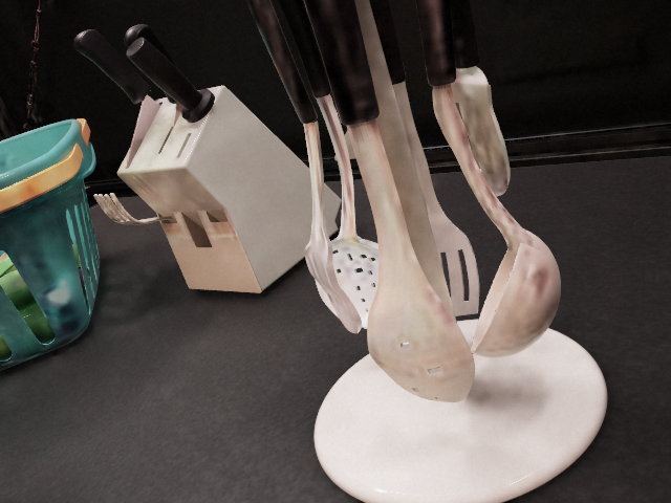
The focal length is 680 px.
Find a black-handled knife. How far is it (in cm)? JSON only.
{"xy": [96, 51], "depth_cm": 43.0}
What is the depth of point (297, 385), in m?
0.344
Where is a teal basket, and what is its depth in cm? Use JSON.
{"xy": [34, 171], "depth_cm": 41.4}
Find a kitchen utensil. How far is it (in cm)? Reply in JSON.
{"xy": [268, 30], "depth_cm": 23.1}
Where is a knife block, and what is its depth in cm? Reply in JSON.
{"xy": [223, 209], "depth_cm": 42.8}
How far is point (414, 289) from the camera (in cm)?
23.1
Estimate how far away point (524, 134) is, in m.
0.551
